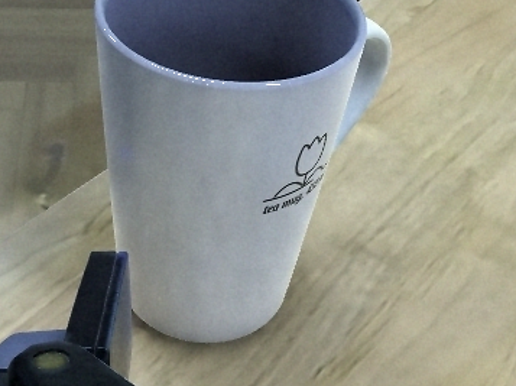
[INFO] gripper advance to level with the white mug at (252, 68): 151 mm
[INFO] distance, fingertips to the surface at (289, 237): 113 mm
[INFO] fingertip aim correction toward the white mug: left by 9 mm, up by 12 mm
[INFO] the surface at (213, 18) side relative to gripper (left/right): left
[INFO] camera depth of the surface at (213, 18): 298 mm
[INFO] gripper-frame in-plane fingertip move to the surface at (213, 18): left by 24 mm, up by 32 mm
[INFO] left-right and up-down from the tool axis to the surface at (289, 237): right by 3 mm, down by 38 mm
